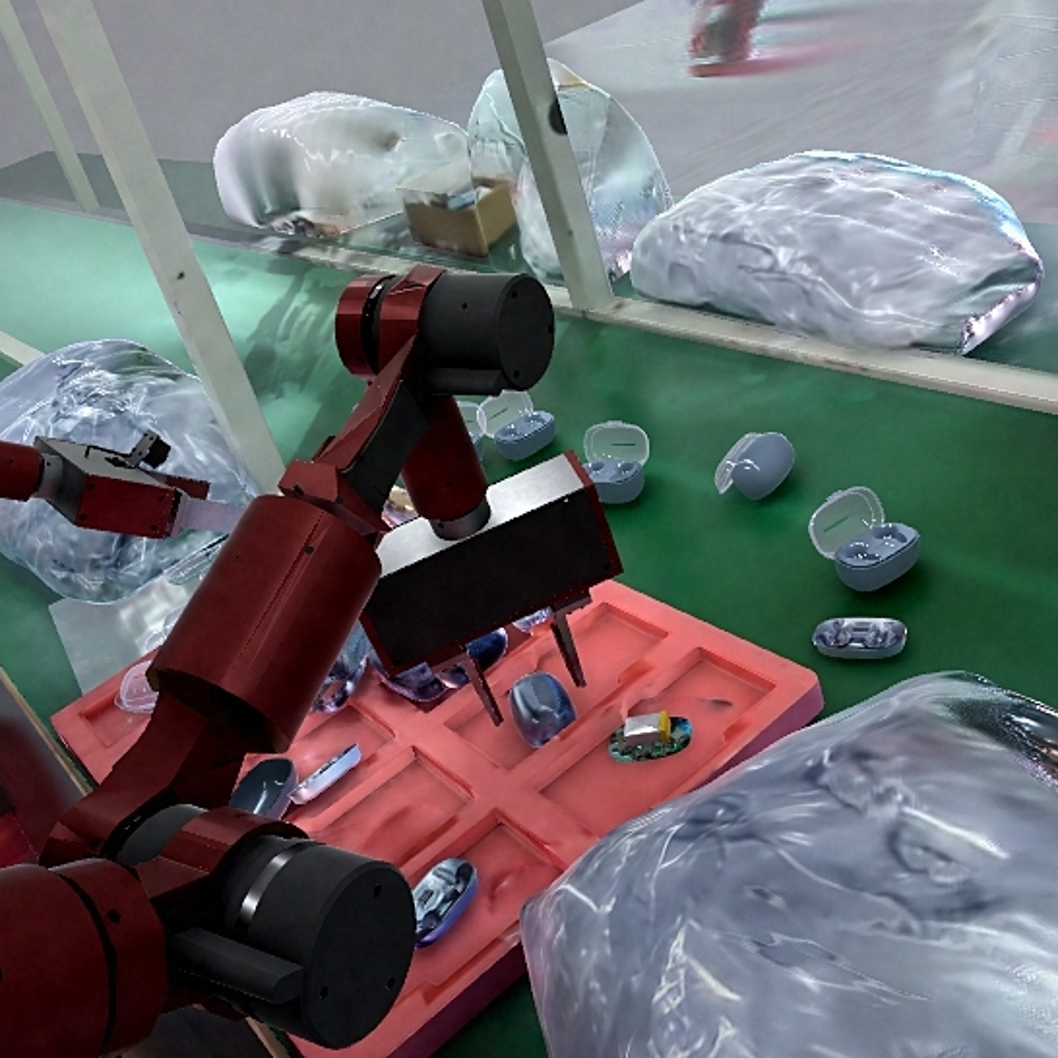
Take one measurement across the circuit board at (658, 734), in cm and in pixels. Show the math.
True size ≈ 5.4 cm
Endpoints: (608, 743), (691, 729)
Size in the image = sqrt((691 - 608)^2 + (743 - 729)^2) = 84 px
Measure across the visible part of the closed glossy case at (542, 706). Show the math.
True size ≈ 4.0 cm
Endpoints: (513, 721), (567, 694)
Size in the image = sqrt((567 - 513)^2 + (721 - 694)^2) = 60 px
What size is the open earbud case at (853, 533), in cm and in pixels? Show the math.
True size ≈ 7.4 cm
Endpoints: (821, 505), (901, 575)
Size in the image = sqrt((901 - 821)^2 + (575 - 505)^2) = 106 px
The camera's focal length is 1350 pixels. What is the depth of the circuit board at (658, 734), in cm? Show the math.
Depth = focal length * true size / size in the image = 1350 * 5.4 / 84 = 86.8 cm
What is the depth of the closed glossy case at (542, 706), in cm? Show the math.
Depth = focal length * true size / size in the image = 1350 * 4.0 / 60 = 90.0 cm
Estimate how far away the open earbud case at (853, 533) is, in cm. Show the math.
Depth = focal length * true size / size in the image = 1350 * 7.4 / 106 = 94.2 cm
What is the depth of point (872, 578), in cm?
93.0
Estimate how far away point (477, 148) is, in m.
1.771
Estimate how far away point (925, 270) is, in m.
1.277
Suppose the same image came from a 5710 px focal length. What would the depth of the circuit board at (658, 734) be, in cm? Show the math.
Depth = focal length * true size / size in the image = 5710 * 5.4 / 84 = 367.1 cm
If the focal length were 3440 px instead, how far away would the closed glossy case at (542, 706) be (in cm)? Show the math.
Depth = focal length * true size / size in the image = 3440 * 4.0 / 60 = 229.3 cm
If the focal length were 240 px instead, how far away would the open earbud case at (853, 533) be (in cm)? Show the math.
Depth = focal length * true size / size in the image = 240 * 7.4 / 106 = 16.8 cm
